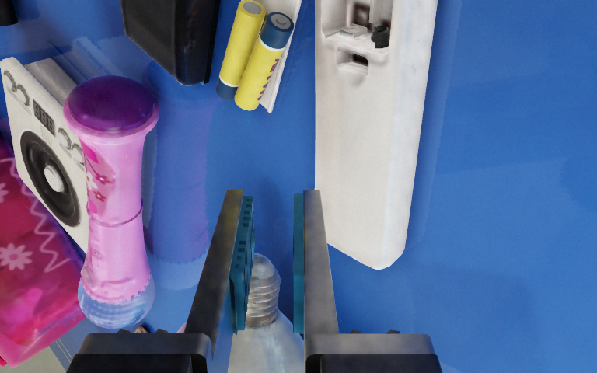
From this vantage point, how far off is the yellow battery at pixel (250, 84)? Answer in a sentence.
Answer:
It's about 221mm away.
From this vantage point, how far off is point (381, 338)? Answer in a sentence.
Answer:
It's about 119mm away.
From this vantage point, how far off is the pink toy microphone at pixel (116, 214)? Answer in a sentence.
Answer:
It's about 322mm away.
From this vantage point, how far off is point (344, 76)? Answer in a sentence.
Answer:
It's about 181mm away.
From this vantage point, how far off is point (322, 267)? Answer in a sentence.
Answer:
It's about 154mm away.
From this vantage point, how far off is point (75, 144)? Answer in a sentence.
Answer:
It's about 331mm away.
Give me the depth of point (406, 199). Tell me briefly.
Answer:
Maybe 199mm.
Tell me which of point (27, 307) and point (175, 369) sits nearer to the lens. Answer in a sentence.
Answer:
That's point (175, 369).
